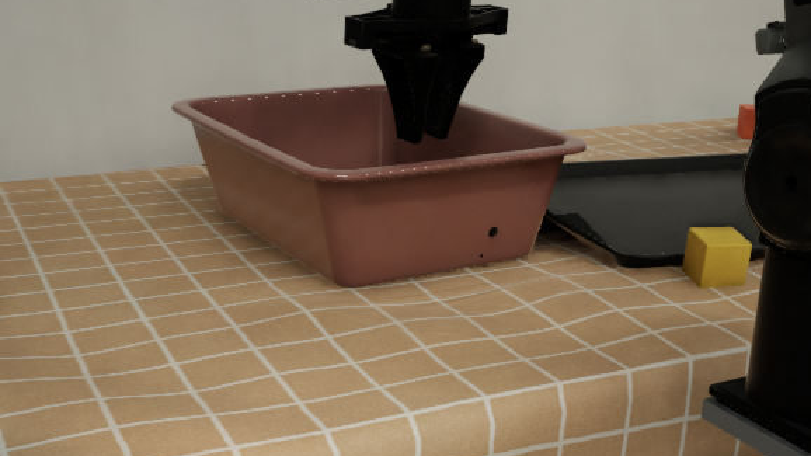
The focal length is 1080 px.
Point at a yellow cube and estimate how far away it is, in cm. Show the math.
Location: (728, 264)
Endpoints: (683, 258), (748, 258)
Apparent size = 748 - 683 = 65 px
Real size: about 4.7 cm
Depth = focal length * real size / apparent size = 1080 * 4.7 / 65 = 78.1 cm
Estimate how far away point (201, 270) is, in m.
0.79
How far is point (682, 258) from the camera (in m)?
0.81
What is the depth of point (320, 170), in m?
0.69
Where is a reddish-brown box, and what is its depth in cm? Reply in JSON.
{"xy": [305, 180], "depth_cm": 72.3}
